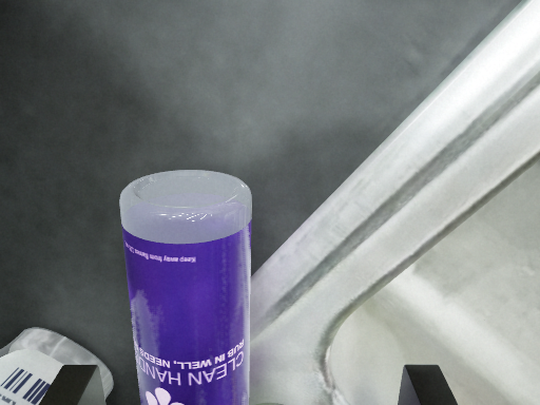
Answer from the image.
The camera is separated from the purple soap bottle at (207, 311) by 6.1 inches.
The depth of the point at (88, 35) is 6.7 inches.
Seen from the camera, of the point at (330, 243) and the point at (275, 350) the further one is the point at (275, 350).
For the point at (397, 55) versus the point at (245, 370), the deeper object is the point at (245, 370).
